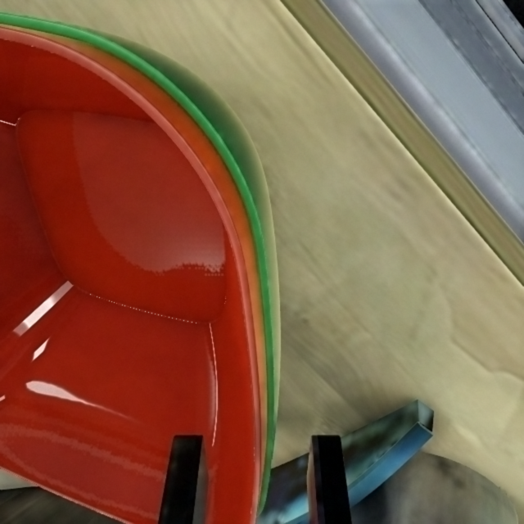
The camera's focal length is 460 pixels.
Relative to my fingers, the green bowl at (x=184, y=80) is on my left.
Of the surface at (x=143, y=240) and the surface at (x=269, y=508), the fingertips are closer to the surface at (x=143, y=240).
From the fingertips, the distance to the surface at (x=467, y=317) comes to 11.7cm.
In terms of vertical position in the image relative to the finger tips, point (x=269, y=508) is further down.
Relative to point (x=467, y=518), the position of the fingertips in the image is higher.
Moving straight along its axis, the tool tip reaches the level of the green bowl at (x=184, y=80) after 3.5cm.
